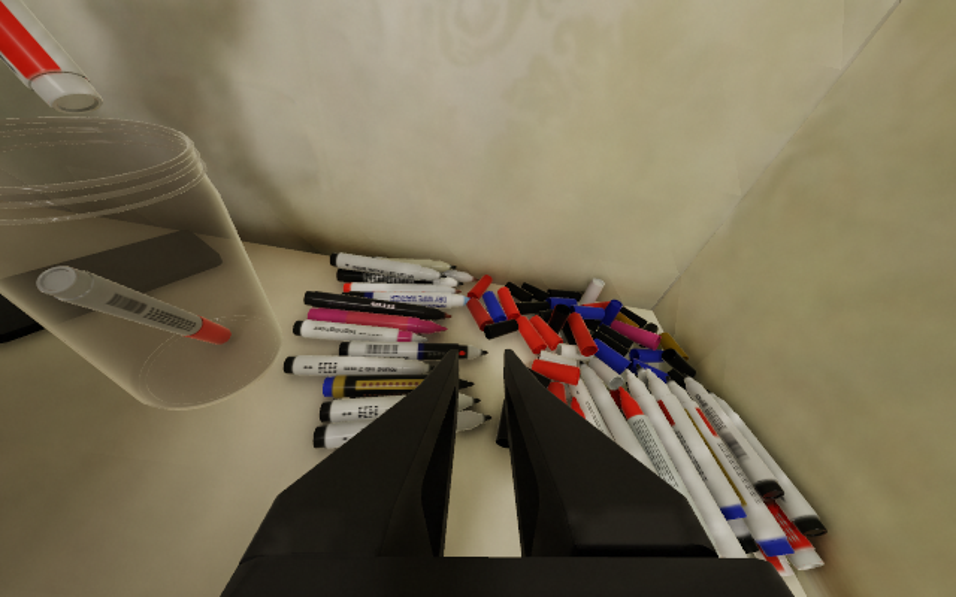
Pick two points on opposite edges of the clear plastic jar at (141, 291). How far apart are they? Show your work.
True span ≈ 17.9 cm
Endpoints: (141, 122), (141, 402)
Span in pixels = 402 - 122 = 280 px
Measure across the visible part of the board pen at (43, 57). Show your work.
True span ≈ 1.9 cm
Endpoints: (20, 78), (59, 45)
Span in pixels = √((59 - 20)² + (78 - 45)²) = 51 px
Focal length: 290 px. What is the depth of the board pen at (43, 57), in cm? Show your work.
Depth = focal length × true span / span in pixels = 290 × 1.9 / 51 = 10.8 cm
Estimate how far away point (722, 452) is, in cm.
22.3
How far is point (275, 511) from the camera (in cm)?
4.2
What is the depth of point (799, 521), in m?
0.191
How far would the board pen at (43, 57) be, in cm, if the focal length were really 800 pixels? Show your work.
Depth = focal length × true span / span in pixels = 800 × 1.9 / 51 = 29.8 cm
